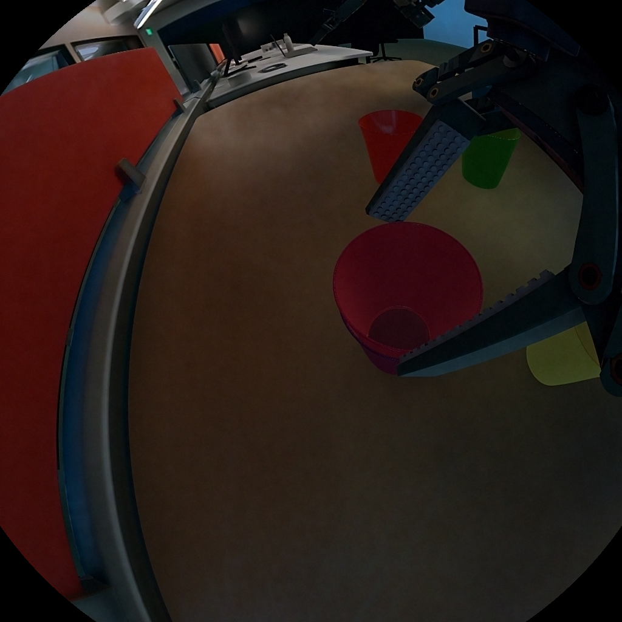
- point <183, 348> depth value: 0.256 m.
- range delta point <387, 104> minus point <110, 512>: 0.271 m.
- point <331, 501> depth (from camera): 0.161 m.
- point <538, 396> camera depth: 0.151 m.
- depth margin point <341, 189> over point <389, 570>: 0.188 m.
